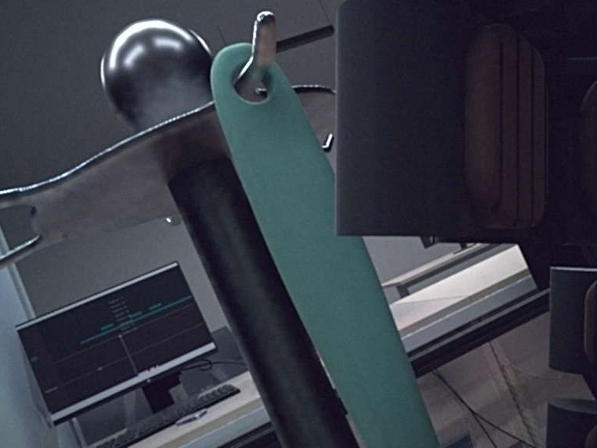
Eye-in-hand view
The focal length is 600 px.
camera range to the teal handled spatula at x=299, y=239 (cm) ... 10.7
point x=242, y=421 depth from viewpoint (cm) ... 141.9
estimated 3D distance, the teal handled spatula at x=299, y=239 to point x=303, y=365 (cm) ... 5.4
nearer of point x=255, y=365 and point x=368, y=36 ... point x=368, y=36
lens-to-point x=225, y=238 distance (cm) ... 15.1
